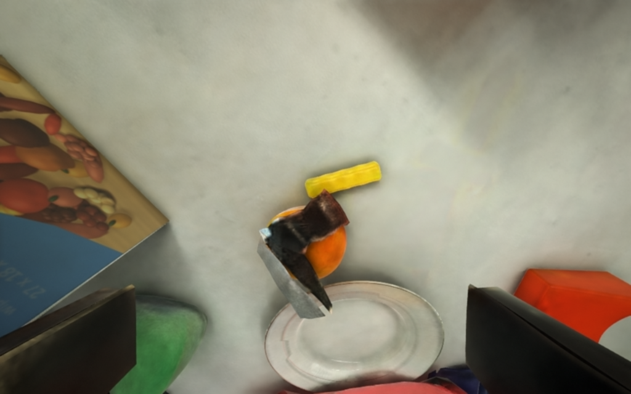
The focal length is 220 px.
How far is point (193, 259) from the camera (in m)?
0.191
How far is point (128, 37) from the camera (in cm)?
13.5
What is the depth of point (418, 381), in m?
0.245
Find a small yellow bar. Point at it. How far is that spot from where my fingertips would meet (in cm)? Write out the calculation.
Where the fingertips would meet: at (302, 298), depth ≈ 7.0 cm
Small yellow bar: at (349, 179), depth ≈ 15.3 cm
Ahead = object depth − fingertip depth = 15.3 − 7.0 = 8.3 cm
Right of the fingertips ≈ 2.7 cm
Down from the fingertips ≈ -4.4 cm
Total distance = √(ahead² + right² + down²) = √(8.3² + 2.7² + (-4.4)²) = 9.8 cm
